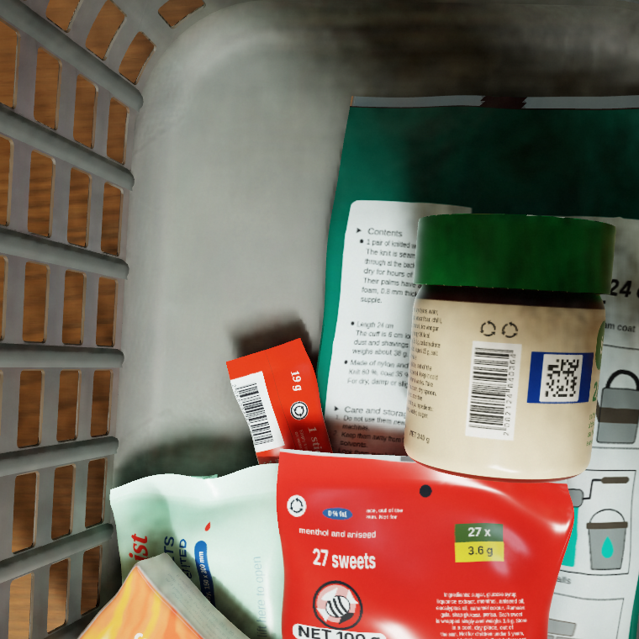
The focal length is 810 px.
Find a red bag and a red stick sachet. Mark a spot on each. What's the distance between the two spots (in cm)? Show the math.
Red bag: pixel (418, 562), depth ≈ 30.0 cm
Red stick sachet: pixel (279, 415), depth ≈ 32.2 cm
Gap in the image plane ≈ 7.6 cm
Depth gap = 32.2 - 30.0 = 2.2 cm
Total distance = sqrt(gap in the image plane^2 + depth gap^2) = sqrt(7.6^2 + 2.2^2) = 7.9 cm
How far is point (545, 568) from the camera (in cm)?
30.0
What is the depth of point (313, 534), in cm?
30.3
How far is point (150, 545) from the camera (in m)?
0.323
